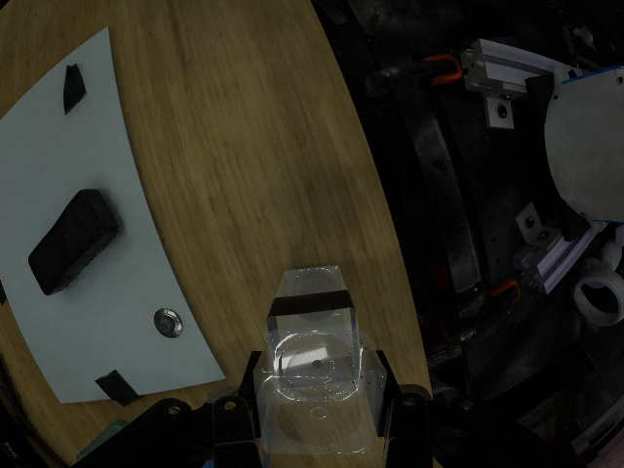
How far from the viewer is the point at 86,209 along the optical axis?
20.3cm

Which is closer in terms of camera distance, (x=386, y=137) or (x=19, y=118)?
(x=19, y=118)

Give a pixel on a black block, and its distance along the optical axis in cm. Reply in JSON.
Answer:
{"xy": [77, 225], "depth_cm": 20.5}

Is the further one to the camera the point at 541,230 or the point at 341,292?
the point at 541,230

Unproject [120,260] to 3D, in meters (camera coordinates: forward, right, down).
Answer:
(0.239, -0.184, 0.026)

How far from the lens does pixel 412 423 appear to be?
71 mm

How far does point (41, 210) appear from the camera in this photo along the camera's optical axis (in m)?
0.23

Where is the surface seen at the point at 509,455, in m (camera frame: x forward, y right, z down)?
(0.051, 0.054, 0.061)

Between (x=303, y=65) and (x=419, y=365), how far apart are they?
0.31 metres

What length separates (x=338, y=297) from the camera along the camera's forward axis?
0.519 feet

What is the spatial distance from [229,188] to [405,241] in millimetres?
880

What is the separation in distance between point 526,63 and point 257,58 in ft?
0.86

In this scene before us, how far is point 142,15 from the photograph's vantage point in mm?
211

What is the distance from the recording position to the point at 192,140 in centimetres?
23.2

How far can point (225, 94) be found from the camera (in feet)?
0.75

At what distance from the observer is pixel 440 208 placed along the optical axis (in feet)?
0.91

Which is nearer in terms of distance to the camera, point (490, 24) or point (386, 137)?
point (490, 24)

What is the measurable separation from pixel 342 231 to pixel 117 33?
31.7cm
